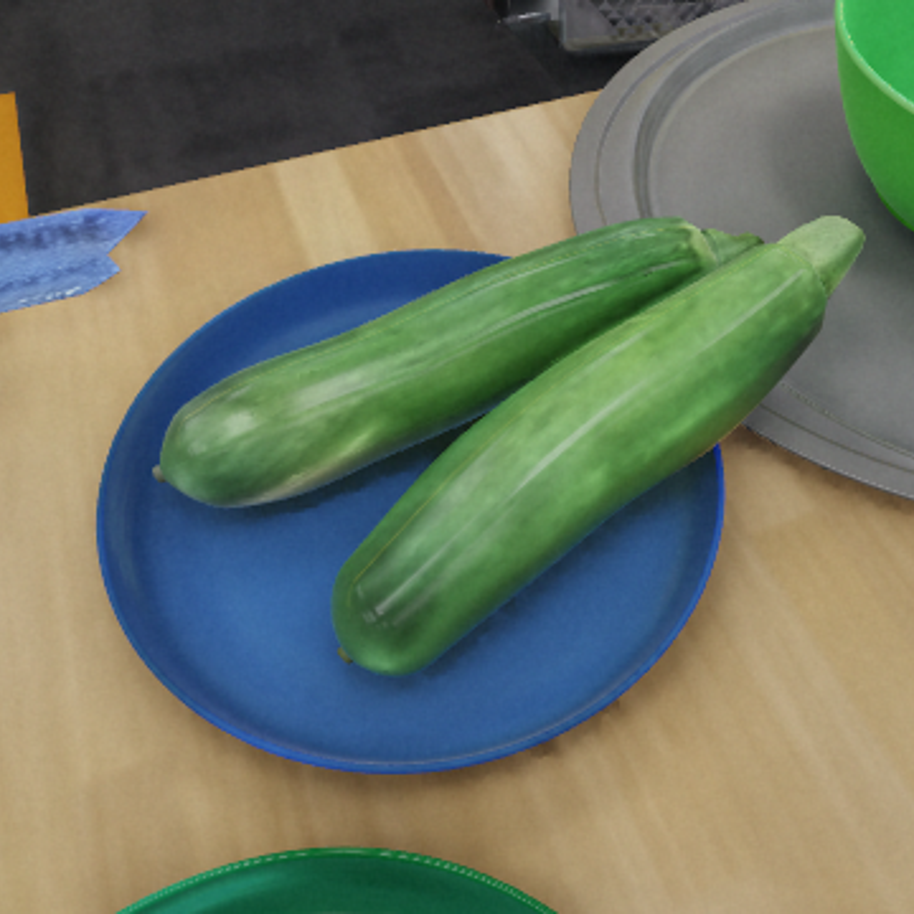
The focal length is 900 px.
the green zucchini at (608, 453) size along longest axis ... 19 centimetres
the green zucchini at (608, 453) grasp width ... 4 centimetres
